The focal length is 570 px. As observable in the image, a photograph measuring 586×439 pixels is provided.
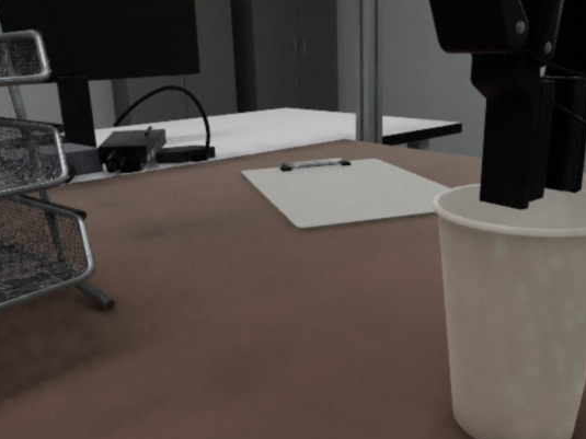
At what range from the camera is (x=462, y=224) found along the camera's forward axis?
22.5 cm

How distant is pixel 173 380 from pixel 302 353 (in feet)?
0.249

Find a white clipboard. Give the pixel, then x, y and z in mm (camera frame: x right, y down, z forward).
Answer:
(342, 198), at (58, -24, 670)

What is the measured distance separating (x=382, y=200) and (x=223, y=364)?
368mm

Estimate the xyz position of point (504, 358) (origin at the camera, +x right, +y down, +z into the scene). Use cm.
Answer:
(8.6, 5.7, 23.4)

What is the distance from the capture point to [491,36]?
0.603 ft

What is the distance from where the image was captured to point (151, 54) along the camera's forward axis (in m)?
1.154

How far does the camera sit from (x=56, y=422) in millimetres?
284

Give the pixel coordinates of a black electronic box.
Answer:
(129,156)

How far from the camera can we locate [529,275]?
0.713 feet

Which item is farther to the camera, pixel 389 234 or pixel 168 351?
pixel 389 234

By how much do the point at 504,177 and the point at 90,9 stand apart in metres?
1.033

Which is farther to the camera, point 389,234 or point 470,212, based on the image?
point 389,234

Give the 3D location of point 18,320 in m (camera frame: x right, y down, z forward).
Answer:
(-0.190, 0.070, 0.397)

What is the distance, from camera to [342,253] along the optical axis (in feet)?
1.645

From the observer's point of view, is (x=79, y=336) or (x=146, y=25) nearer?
(x=79, y=336)

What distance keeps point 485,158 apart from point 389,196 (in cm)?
44.8

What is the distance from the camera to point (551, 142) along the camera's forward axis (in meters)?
0.231

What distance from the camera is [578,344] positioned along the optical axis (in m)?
0.230
